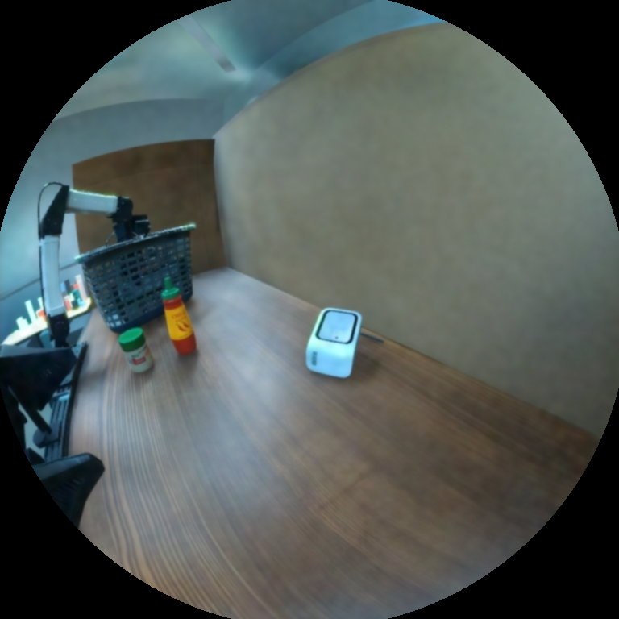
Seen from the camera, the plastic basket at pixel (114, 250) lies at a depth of 42 cm.
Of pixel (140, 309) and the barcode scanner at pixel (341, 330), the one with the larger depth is pixel (140, 309).
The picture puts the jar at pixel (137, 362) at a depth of 37 cm.
